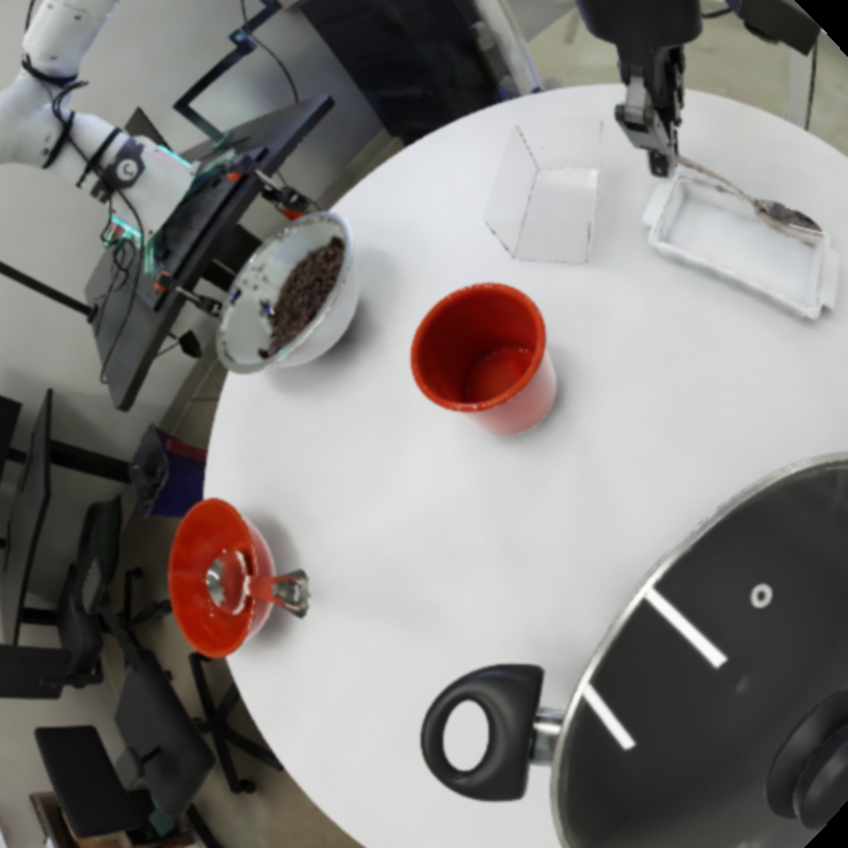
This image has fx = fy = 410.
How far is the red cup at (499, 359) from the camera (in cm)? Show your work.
Actual size ≈ 10.8 cm
Edges: (424, 316), (556, 392)
Size in the image = √((556 - 424)² + (392 - 316)²) = 152 px
Depth = focal length × actual size / size in the image = 410 × 10.8 / 152 = 29.1 cm
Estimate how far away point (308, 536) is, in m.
0.376
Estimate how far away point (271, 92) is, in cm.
127.5
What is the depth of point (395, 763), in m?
0.261
